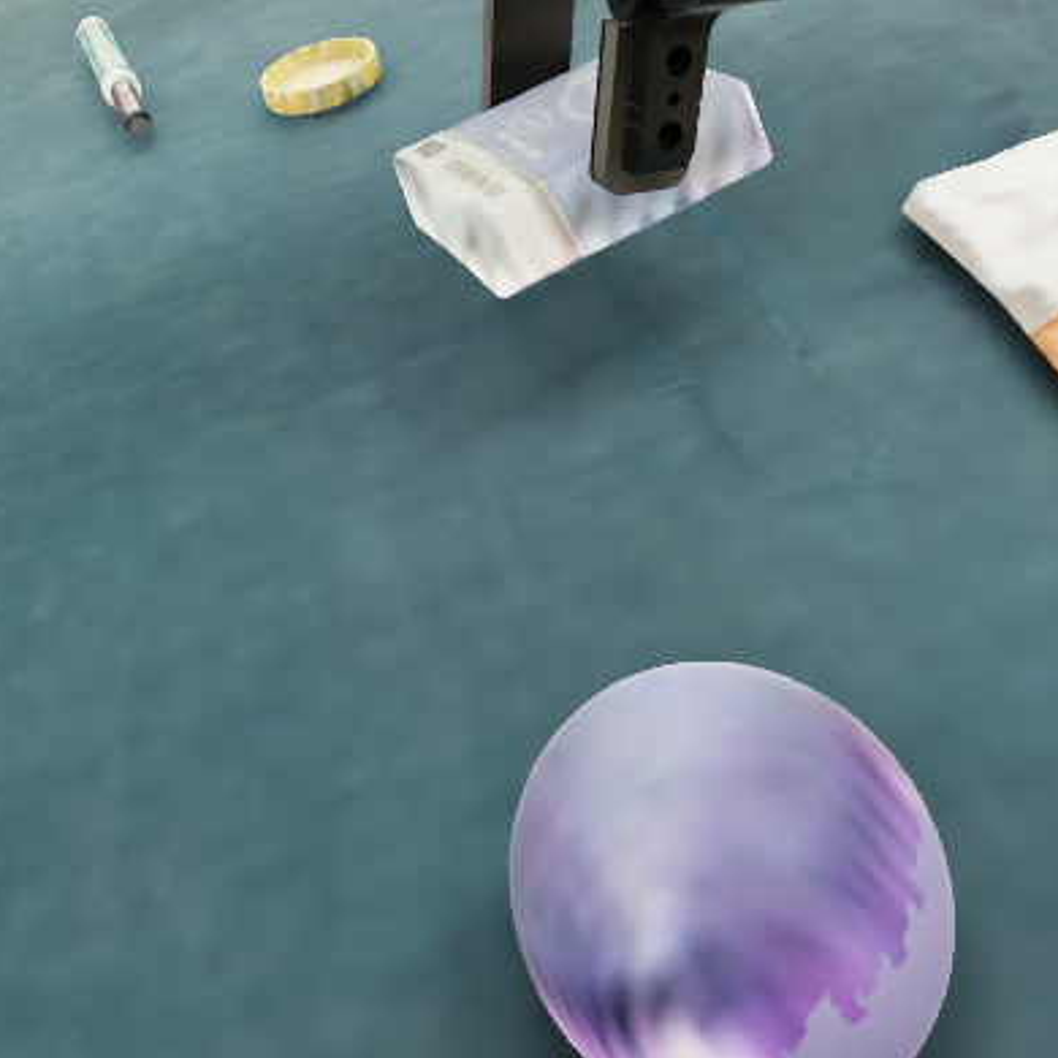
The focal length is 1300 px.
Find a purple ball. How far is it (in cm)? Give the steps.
Location: (671, 912)
Edges: (510, 899), (952, 899)
Size in pixels = 952 - 510 = 442 px
True size ≈ 5.4 cm
Distance = focal length * true size / size in pixels = 1300 * 5.4 / 442 = 15.9 cm
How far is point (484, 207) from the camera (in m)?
0.286
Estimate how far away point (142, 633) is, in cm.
29.4
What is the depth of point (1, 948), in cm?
23.7
